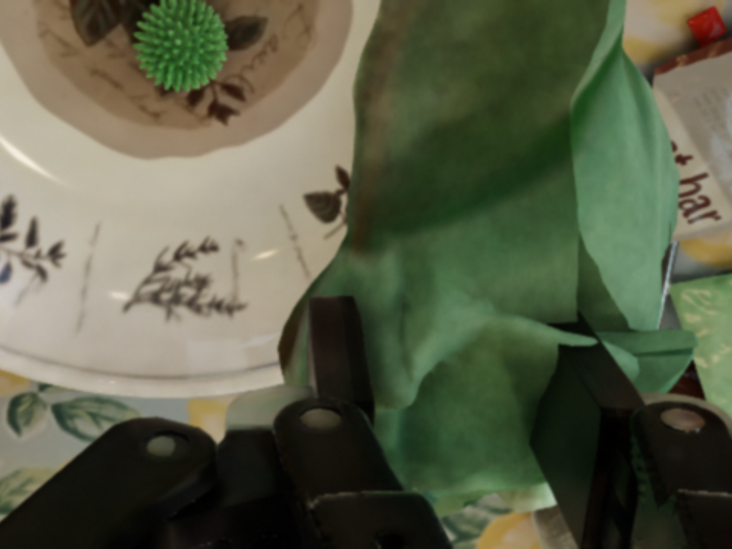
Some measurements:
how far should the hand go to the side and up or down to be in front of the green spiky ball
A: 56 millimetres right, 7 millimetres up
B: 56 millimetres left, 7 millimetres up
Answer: B
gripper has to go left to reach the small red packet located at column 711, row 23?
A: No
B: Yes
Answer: A
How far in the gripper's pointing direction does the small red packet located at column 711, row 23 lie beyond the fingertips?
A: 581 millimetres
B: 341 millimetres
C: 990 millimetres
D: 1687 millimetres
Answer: B
